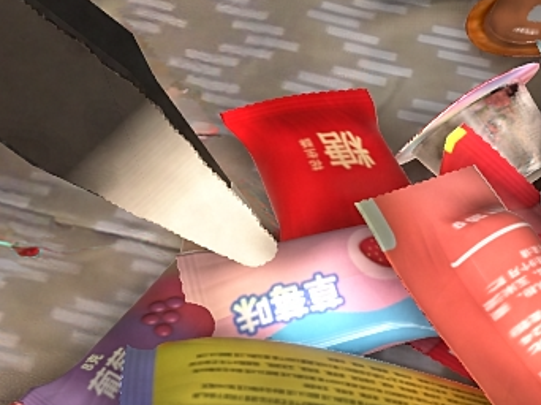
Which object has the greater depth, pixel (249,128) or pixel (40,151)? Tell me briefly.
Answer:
Of pixel (249,128) and pixel (40,151), the one with the larger depth is pixel (249,128).
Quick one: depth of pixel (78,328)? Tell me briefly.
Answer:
Seen from the camera, pixel (78,328) lies at a depth of 49.5 centimetres.
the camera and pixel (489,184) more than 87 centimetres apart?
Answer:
No
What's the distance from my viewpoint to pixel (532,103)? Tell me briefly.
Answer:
Relative to the camera, pixel (532,103) sits at a depth of 54.8 centimetres.
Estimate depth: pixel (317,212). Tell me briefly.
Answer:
From where the picture was taken, pixel (317,212) is about 52.5 centimetres away.
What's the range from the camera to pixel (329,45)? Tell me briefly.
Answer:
Along the camera's viewing axis, pixel (329,45) is 61.0 centimetres out.
